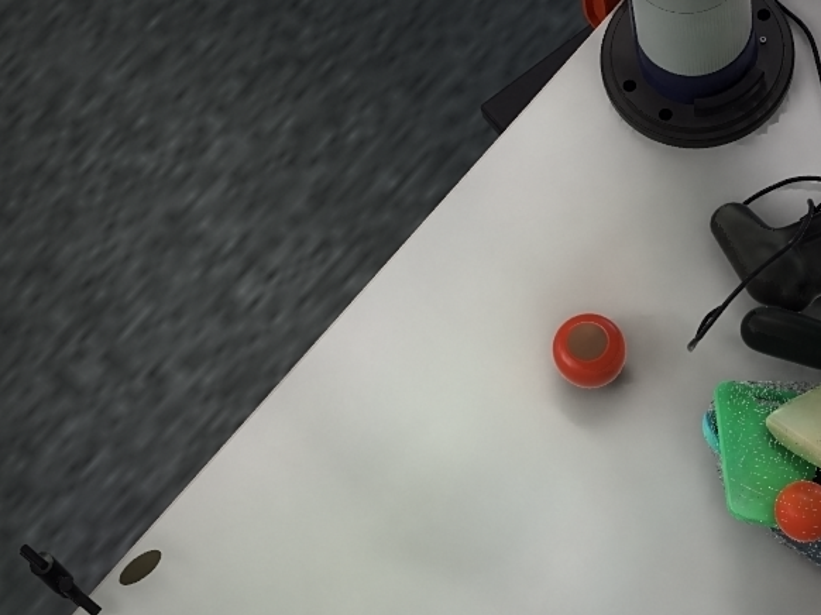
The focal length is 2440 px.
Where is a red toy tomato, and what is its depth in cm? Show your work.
Position in the image: (590, 351)
Opposite edges: (589, 313), (589, 387)
Size in pixels = 387 - 313 = 74 px
Physical size ≈ 5.8 cm
Distance from the camera = focal length * physical size / size in pixels = 2440 * 5.8 / 74 = 191.2 cm
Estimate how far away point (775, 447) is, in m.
1.817
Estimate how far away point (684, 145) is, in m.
1.964
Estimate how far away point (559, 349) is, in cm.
187.7
